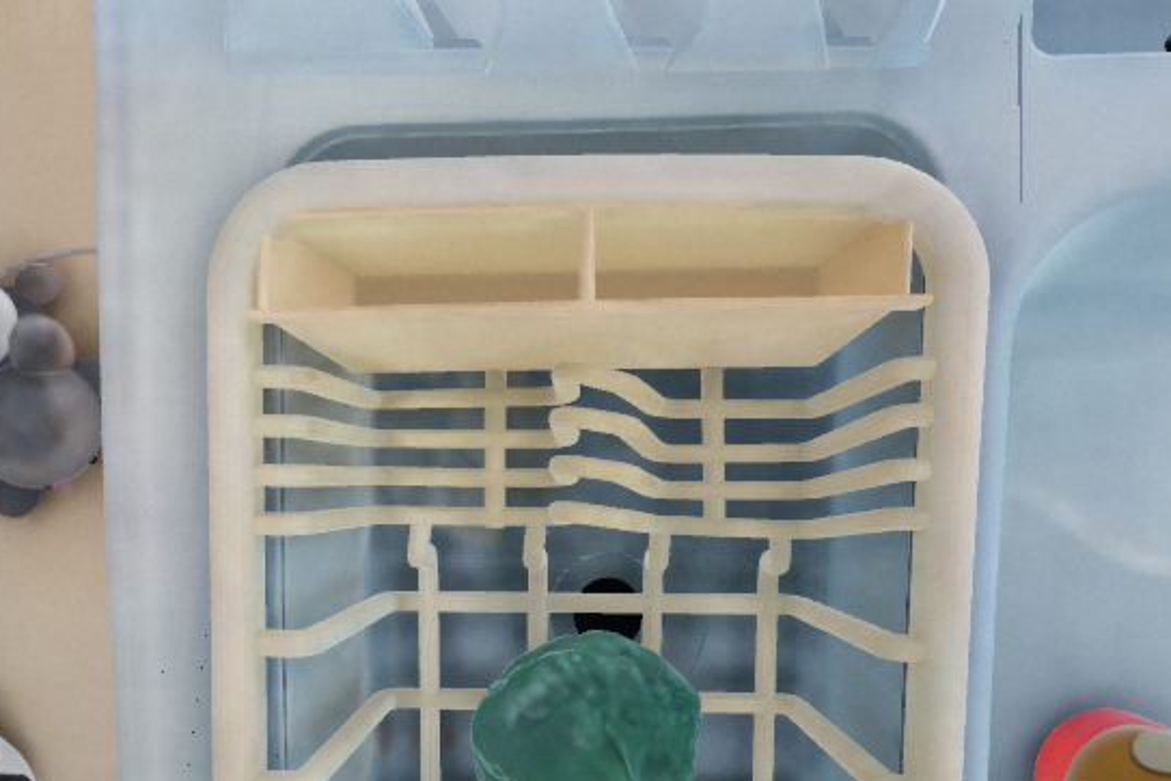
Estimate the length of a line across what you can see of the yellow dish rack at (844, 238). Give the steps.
Real size ≈ 13.0 cm
Edge pixels: (211, 595), (970, 595)
Size in pixels = 970 − 211 = 759 px
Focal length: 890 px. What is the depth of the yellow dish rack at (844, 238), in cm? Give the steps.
Distance = focal length × real size / size in pixels = 890 × 13.0 / 759 = 15.2 cm
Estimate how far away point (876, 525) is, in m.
0.157
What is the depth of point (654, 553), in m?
0.193
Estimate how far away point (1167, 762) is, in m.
0.179
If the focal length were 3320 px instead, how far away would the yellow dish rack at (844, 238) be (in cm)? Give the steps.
Distance = focal length × real size / size in pixels = 3320 × 13.0 / 759 = 56.9 cm
